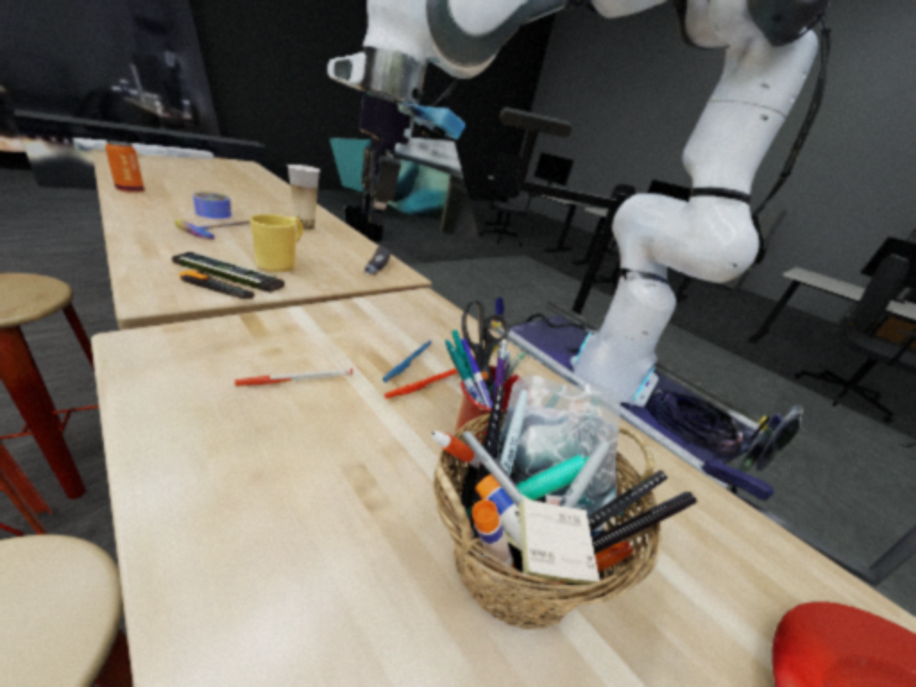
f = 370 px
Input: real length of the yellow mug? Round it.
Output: 13 cm
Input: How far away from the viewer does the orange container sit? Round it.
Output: 101 cm
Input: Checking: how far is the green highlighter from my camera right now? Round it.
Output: 30 cm
